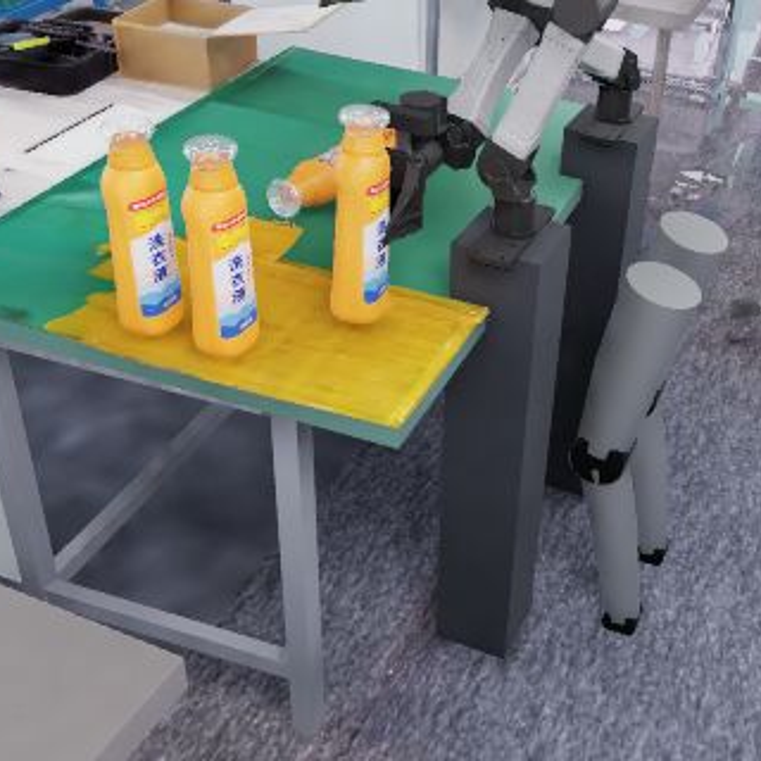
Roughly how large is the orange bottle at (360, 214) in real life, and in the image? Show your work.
Actual span ~ 25.7 cm
Edges: (358, 322), (362, 138)
Span in pixels = sqrt((362 - 358)**2 + (322 - 138)**2) = 184 px
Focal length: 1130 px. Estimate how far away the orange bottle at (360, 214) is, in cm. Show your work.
Distance from the camera = focal length * actual span / span in pixels = 1130 * 25.7 / 184 = 157.8 cm
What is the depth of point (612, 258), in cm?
215.1
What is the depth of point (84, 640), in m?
1.071
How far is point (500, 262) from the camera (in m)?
1.604
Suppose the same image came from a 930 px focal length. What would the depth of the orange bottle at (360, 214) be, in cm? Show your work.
Distance from the camera = focal length * actual span / span in pixels = 930 * 25.7 / 184 = 129.9 cm
